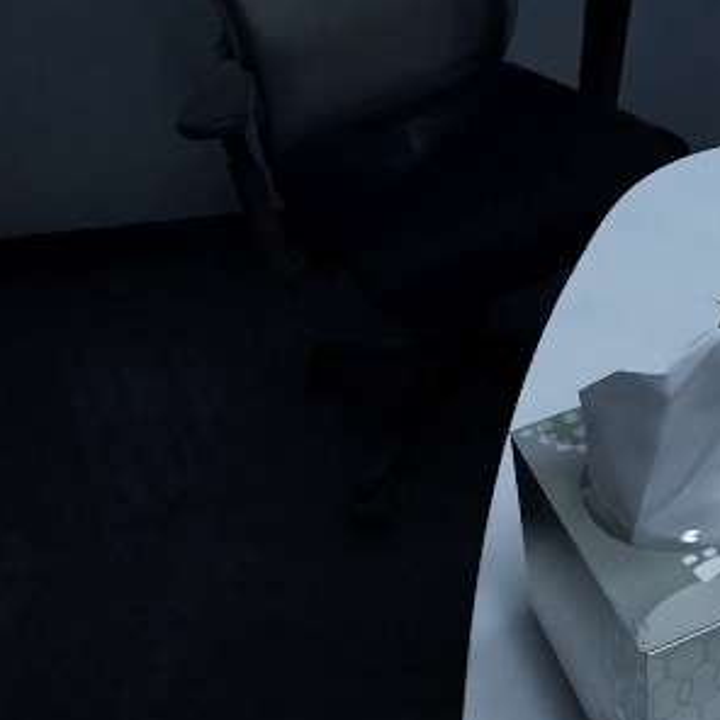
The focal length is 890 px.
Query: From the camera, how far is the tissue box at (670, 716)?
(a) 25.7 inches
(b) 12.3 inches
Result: (b)
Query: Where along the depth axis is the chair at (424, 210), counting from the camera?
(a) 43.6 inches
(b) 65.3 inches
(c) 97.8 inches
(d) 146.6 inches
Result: (a)
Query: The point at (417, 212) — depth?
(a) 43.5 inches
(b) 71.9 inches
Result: (a)
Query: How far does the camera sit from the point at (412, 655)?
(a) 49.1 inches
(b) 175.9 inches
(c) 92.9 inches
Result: (a)
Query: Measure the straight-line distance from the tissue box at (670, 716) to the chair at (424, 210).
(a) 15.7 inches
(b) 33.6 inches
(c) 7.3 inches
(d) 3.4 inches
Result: (b)
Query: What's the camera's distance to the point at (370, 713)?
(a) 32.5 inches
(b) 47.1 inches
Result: (b)
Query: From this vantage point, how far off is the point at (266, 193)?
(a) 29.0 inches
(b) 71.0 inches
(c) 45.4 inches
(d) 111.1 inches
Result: (c)
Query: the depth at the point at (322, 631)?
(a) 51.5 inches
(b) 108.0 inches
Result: (a)
